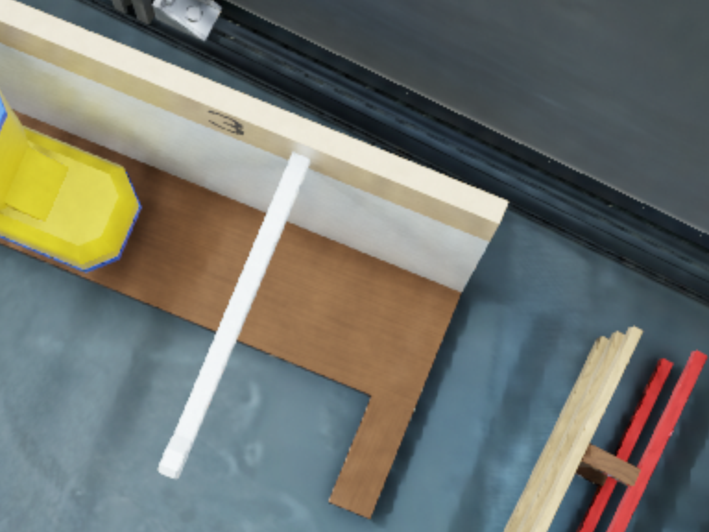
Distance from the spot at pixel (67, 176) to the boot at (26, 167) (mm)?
21 millimetres
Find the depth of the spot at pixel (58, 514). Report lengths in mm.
1071 millimetres
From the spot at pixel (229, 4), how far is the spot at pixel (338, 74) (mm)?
67 millimetres
